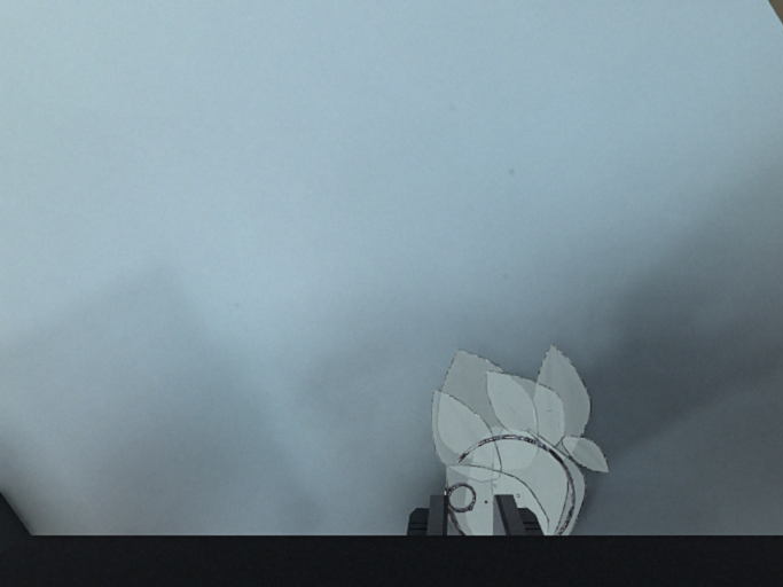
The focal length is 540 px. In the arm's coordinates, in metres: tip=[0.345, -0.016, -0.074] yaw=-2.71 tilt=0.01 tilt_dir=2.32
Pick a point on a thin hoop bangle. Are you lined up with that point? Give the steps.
Thin hoop bangle: at (479, 444)
Where the gripper would land: (469, 503)
Offset right in the picture ≈ 0.004 m
Offset up in the picture ≈ 0.025 m
Picture right, in the arm's axes = (cos(yaw), sin(yaw)) = (cos(-2.71), sin(-2.71)) = (-0.908, -0.418)
Picture up, in the arm's axes = (-sin(yaw), cos(yaw)) = (0.418, -0.908)
Move = offset right · picture right + offset up · picture up = 0.004 · (-0.908, -0.418) + 0.025 · (0.418, -0.908) = (0.007, -0.024) m
Target = tip + move = (0.345, -0.016) + (0.007, -0.024) = (0.352, -0.040) m
Distance to move = √(0.007² + (-0.024)²) = 0.025 m
Lined up (within 0.02 m)? 0.025 ≥ 0.02, so no
